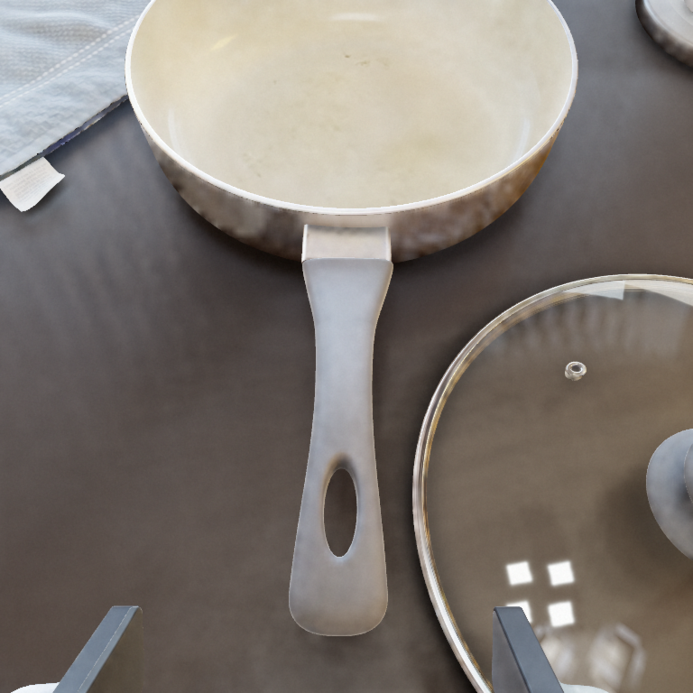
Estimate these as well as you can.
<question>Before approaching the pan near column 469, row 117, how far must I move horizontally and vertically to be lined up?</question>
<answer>9.3 cm right / 20.2 cm up.</answer>
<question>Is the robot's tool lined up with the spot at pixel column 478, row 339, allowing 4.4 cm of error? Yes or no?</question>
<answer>No.</answer>
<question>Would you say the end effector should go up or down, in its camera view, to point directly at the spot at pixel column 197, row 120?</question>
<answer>Up.</answer>
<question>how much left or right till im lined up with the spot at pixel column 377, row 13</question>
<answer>3.1 cm right.</answer>
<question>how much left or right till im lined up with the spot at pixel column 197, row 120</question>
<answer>9.6 cm left.</answer>
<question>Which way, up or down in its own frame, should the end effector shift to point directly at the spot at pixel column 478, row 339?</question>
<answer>Up.</answer>
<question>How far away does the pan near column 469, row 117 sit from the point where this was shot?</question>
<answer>42.7 cm.</answer>
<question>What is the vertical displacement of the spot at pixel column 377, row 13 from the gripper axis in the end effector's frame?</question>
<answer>29.2 cm up.</answer>
